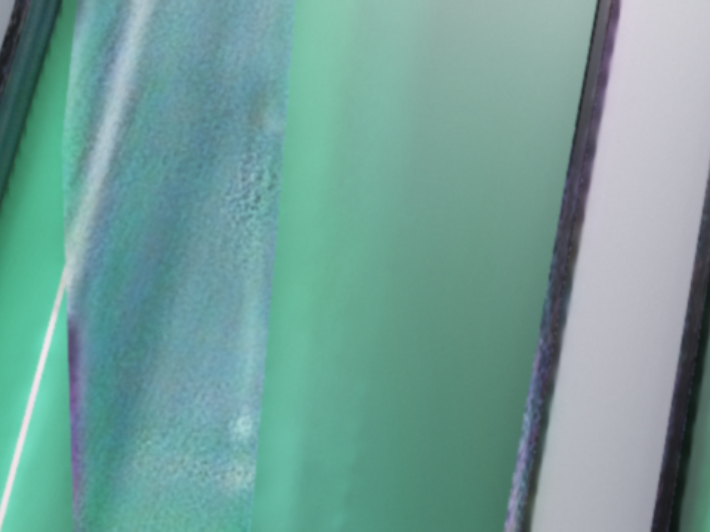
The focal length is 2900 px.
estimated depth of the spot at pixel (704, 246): 1.058 m
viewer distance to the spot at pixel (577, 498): 1.079 m
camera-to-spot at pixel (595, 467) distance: 1.082 m
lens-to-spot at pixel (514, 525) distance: 1.032 m
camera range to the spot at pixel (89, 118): 1.139 m
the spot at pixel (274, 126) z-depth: 1.132 m
